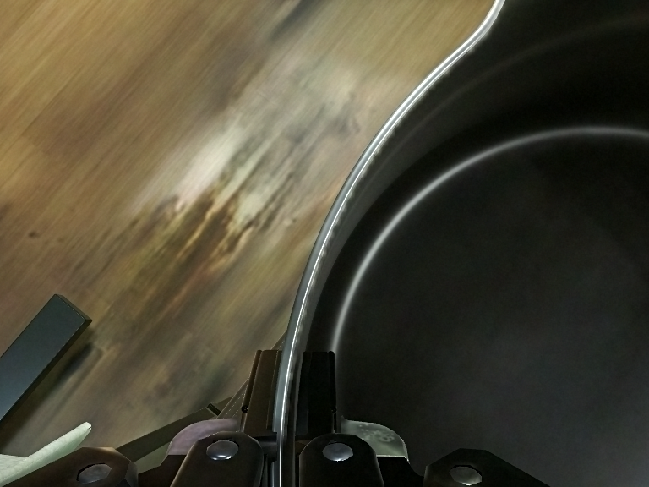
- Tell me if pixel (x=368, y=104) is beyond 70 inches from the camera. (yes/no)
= No
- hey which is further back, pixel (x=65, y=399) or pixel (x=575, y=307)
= pixel (x=65, y=399)
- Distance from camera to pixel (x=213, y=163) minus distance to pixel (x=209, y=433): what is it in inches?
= 40.3
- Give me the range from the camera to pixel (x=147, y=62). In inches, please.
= 45.9
